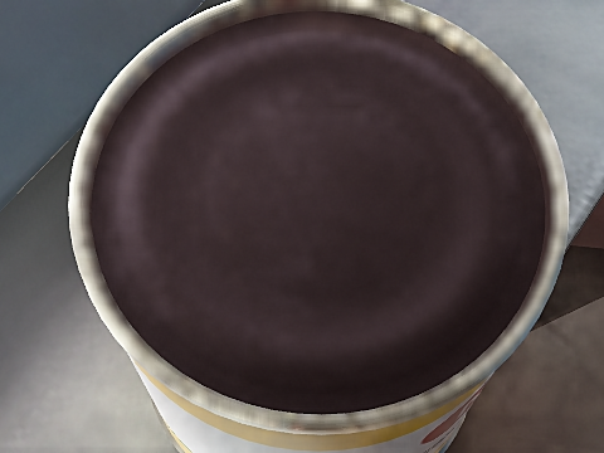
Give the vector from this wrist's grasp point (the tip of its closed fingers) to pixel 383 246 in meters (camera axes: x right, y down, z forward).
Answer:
(0.013, -0.029, 0.021)

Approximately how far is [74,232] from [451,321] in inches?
2.20

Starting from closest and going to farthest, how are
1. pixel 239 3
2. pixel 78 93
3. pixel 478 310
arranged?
pixel 478 310 < pixel 239 3 < pixel 78 93

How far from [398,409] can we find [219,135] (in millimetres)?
51

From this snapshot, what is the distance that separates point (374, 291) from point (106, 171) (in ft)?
0.149

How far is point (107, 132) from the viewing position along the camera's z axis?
142 millimetres

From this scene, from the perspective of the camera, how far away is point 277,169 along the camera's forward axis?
139 mm

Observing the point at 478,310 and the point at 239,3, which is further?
the point at 239,3

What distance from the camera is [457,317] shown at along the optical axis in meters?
0.128

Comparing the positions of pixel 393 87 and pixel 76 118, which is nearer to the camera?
pixel 393 87

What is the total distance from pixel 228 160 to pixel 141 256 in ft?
0.067

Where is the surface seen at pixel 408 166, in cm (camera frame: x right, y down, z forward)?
(1.6, -0.9, 13.9)

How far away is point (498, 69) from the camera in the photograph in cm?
14.4

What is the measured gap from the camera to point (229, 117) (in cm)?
14.4

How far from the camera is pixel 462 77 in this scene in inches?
5.81

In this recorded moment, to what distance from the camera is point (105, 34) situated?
7.50 inches

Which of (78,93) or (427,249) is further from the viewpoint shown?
(78,93)

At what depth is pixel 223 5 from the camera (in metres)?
0.150

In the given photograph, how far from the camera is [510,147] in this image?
142 mm

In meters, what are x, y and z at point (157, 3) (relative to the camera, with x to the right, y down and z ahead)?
(-0.032, -0.049, 0.197)

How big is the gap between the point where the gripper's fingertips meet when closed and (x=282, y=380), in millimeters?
17

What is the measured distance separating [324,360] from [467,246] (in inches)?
1.09

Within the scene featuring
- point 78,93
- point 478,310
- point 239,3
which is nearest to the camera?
point 478,310

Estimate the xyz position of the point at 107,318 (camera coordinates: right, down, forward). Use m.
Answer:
(-0.027, 0.013, 0.126)

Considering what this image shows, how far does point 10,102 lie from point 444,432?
10.5 centimetres

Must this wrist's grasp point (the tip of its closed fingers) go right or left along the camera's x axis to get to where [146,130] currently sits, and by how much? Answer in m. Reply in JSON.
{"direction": "left", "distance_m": 0.023}
